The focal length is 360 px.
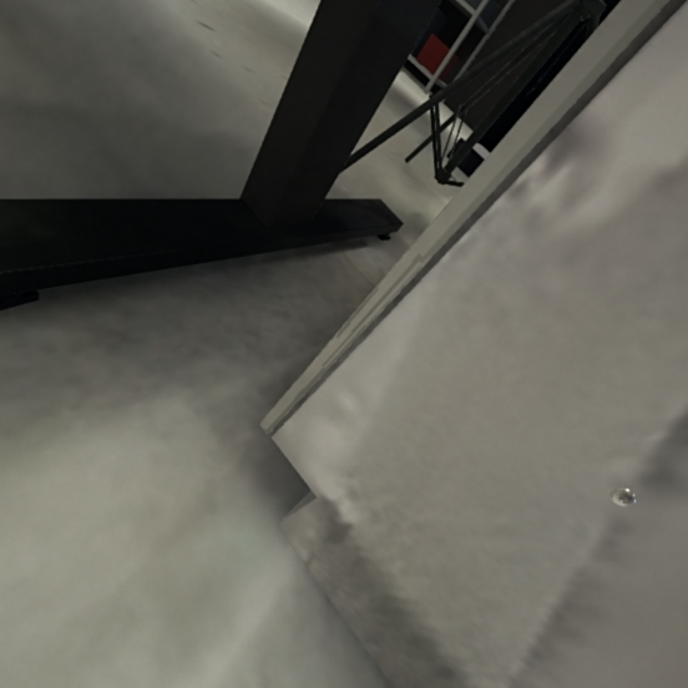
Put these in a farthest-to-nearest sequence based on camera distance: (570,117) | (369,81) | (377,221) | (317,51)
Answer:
(377,221) > (369,81) > (317,51) > (570,117)

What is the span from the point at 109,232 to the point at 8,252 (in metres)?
0.068

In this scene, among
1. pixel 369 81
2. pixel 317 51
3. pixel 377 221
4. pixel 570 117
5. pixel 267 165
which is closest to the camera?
pixel 570 117

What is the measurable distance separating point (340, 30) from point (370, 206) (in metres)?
0.338

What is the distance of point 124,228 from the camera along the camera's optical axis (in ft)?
0.983

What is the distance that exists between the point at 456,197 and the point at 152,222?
0.968 ft

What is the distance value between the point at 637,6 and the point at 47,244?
325mm

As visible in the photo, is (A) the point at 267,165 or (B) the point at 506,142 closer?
(B) the point at 506,142

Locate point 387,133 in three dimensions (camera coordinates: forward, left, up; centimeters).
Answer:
(62.3, -7.6, 36.8)

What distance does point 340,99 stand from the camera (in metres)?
0.329

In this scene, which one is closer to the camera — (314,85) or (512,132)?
(512,132)

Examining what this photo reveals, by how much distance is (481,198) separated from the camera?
11.6 centimetres

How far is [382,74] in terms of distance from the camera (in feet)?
1.109

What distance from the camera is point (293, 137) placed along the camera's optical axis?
13.96 inches

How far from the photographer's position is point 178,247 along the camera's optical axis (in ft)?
1.053

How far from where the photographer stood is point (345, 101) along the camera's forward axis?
1.102 feet

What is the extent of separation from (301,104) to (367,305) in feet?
0.931

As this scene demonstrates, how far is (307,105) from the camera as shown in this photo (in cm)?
33.4

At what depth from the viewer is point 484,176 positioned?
0.113 metres

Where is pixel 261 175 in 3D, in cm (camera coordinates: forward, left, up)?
(39.4, 9.0, 18.6)

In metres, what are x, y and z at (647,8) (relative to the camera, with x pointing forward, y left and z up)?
(0.083, -0.071, 0.079)

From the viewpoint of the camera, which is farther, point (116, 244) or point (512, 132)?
point (116, 244)

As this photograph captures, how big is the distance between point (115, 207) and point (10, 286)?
0.355ft
